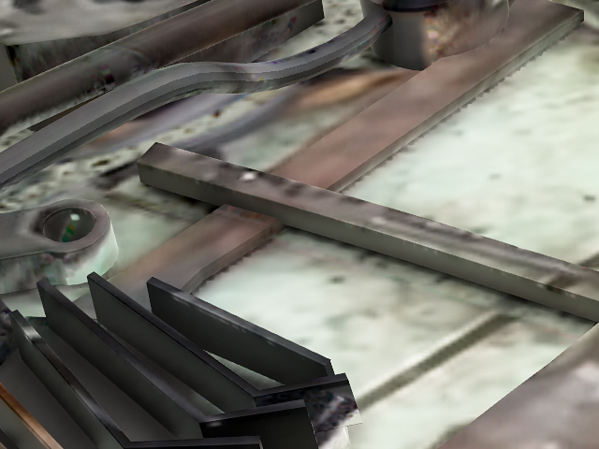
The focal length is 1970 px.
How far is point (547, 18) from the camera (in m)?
0.52
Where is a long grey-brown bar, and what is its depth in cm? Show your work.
Location: (453, 253)
Edges: (365, 247), (379, 204)
Size in pixels = sqrt((379 - 365)**2 + (247 - 204)**2) = 45 px
Physical size ~ 1.1 cm
Depth = focal length * physical size / size in pixels = 1970 * 1.1 / 45 = 48.2 cm
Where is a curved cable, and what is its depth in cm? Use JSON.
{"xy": [69, 130], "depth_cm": 43.3}
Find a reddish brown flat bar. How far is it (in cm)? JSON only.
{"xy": [547, 21], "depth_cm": 51.6}
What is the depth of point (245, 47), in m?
0.52
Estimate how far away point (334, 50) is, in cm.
49.8
